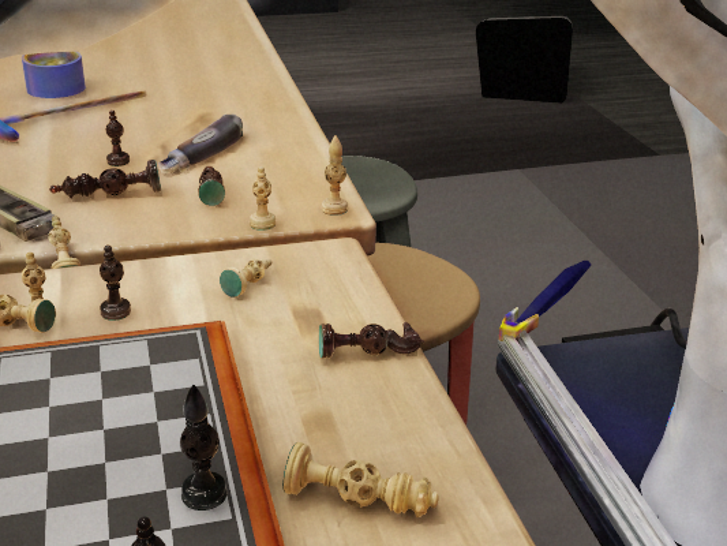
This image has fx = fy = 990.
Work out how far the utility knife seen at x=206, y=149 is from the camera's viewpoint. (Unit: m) 1.250
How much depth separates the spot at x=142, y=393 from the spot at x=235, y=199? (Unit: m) 0.378
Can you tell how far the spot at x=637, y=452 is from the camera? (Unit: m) 0.894
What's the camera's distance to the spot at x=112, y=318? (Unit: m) 0.910
